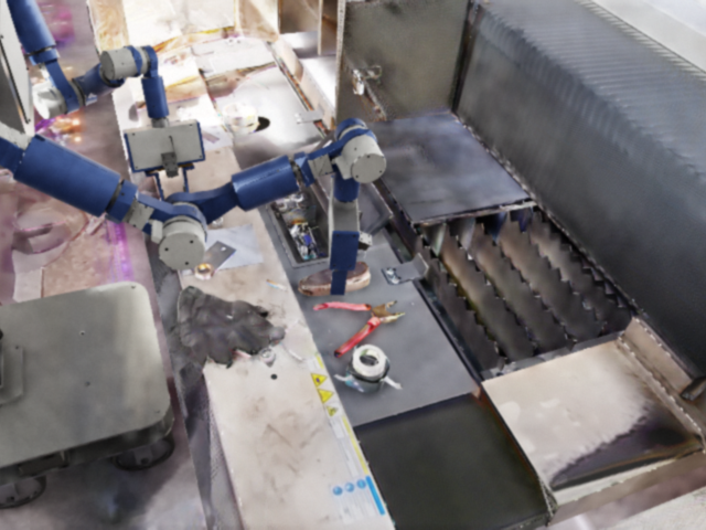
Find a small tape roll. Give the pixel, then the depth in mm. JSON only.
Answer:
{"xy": [381, 359], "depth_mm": 1051}

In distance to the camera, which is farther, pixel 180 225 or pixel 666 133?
pixel 666 133

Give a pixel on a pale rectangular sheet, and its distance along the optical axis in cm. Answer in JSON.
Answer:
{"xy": [247, 255], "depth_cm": 125.7}

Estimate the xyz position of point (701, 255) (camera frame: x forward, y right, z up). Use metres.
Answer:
(0.983, 0.557, 0.015)

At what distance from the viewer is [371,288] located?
1.253m

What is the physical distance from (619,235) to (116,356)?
4.135 feet

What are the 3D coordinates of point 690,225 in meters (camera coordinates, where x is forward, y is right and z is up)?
(0.992, 0.545, 0.063)

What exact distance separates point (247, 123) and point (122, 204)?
889 mm

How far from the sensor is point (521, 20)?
1.344 metres

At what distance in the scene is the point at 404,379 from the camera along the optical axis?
109.8 cm

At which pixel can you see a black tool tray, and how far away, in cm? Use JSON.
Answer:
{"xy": [311, 216], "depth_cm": 152.2}

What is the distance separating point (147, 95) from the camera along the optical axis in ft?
3.903

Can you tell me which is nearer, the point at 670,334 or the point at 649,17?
the point at 670,334

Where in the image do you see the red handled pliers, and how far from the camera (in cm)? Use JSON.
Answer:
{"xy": [381, 318], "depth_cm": 117.3}

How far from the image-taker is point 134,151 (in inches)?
47.74

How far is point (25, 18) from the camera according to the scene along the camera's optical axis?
48.63 inches

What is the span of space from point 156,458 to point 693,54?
169.2cm

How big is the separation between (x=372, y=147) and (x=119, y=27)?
0.991 meters

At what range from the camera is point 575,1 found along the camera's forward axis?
1471 millimetres

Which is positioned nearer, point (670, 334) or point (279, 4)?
point (670, 334)

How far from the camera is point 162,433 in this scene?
1541 mm
